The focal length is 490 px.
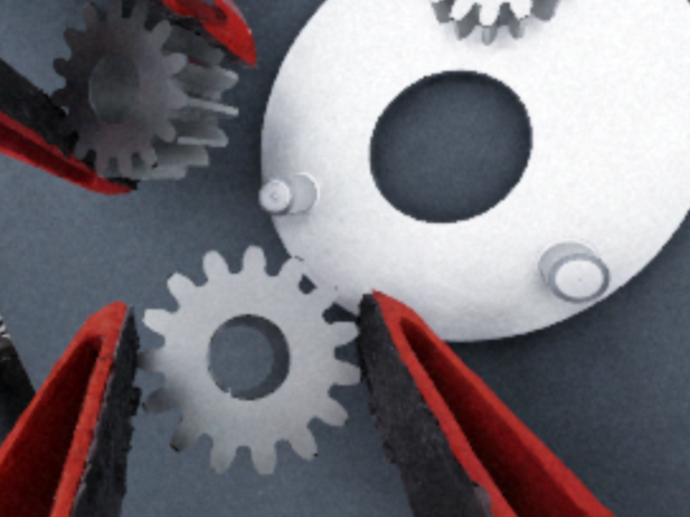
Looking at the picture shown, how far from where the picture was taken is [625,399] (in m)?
0.20

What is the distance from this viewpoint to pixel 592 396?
0.645ft

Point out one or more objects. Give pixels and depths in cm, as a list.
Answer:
- silver carrier plate (645, 140): 17.4 cm
- silver gear (188, 356): 8.4 cm

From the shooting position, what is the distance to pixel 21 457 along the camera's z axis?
0.180 ft

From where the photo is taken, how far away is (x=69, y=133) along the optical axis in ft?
0.37

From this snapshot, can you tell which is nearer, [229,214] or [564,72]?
[564,72]

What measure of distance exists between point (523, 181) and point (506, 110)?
0.03 m

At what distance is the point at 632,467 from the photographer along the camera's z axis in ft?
0.65

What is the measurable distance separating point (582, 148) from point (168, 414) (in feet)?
0.69

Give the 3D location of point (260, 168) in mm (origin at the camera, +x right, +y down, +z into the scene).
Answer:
(-43, -38, 209)

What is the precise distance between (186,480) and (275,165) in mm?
174

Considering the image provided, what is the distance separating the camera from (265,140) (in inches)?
7.79

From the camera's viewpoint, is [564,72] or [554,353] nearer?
[564,72]

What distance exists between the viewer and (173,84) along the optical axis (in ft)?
0.35

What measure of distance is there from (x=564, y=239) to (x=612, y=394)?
5.7cm

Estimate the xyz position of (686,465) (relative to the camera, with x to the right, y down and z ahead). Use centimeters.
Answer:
(10.2, 6.9, 19.4)

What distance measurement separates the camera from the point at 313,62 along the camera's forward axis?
189 millimetres
